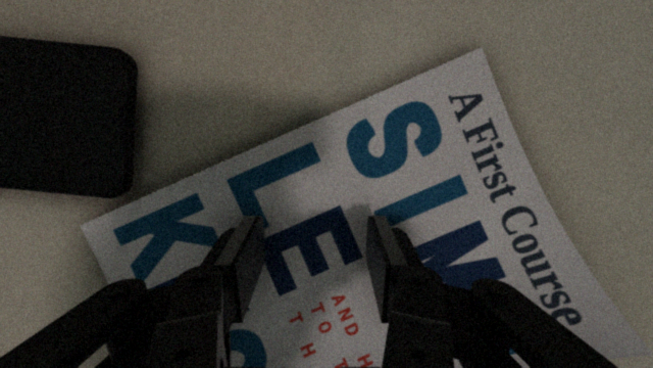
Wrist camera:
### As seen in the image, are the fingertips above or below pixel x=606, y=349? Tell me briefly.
In the image, the fingertips are above pixel x=606, y=349.

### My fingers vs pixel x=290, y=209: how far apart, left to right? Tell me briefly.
Roughly 1.2 cm to the left.

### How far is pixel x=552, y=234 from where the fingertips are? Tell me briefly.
Something like 10.6 cm.

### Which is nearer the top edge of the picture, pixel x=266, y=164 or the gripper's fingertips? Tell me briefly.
Pixel x=266, y=164 is closer to the top edge than the gripper's fingertips.

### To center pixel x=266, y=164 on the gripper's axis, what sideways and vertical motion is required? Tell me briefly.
Move 2.3 cm to the left and 2.6 cm up.

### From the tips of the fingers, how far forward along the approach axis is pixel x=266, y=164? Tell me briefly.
It's 2.5 cm.

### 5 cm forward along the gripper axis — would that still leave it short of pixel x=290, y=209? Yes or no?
No.

